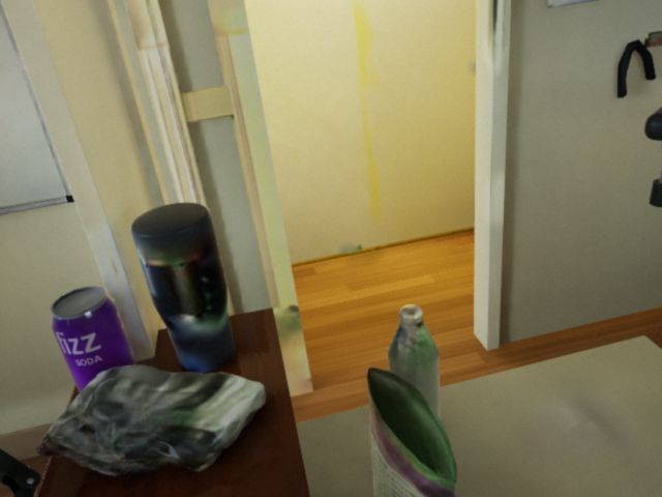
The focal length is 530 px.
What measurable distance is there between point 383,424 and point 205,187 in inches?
53.61

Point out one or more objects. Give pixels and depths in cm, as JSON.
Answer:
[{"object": "plastic bag", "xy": [142, 408], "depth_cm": 48.8}, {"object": "black tumbler", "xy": [177, 228], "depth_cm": 54.0}, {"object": "pouch", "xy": [428, 460], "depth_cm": 54.0}]

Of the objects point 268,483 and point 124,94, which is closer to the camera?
point 268,483

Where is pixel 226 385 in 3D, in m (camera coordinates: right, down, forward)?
(-0.102, 0.133, 0.514)

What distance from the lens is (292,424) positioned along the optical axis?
54.0 centimetres

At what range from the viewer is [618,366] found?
785 millimetres

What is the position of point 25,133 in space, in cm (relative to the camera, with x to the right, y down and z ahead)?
(-87.3, -32.9, 151.8)

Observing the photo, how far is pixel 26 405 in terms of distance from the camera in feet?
6.302

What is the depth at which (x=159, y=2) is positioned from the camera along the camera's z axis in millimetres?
1459

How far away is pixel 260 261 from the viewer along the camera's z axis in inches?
73.29

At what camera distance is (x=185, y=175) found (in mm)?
1656

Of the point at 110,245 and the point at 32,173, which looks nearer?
the point at 110,245

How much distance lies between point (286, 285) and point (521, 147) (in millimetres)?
968

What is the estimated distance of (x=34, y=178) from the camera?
157.6 centimetres

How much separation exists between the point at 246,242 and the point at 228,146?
0.339 meters

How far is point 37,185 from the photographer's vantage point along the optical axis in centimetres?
158.7

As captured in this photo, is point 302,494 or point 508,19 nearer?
point 302,494

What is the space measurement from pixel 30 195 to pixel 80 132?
1.237 meters
